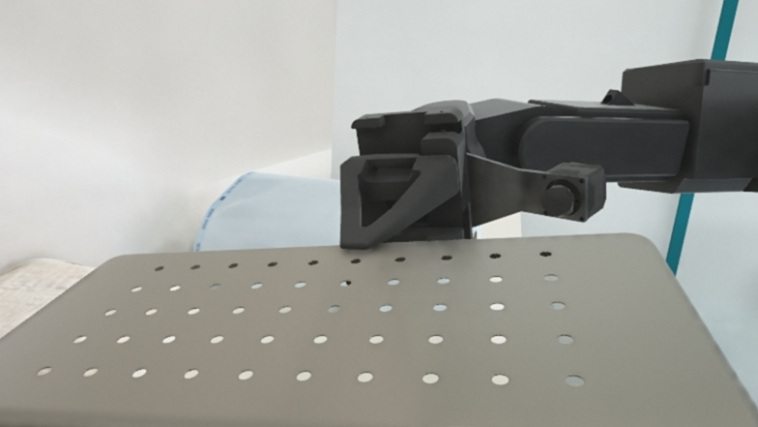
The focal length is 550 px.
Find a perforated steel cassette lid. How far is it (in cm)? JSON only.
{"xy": [636, 409], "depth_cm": 14.0}
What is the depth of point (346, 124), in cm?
156.7
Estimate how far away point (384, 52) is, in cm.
149.6
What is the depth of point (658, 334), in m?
0.17
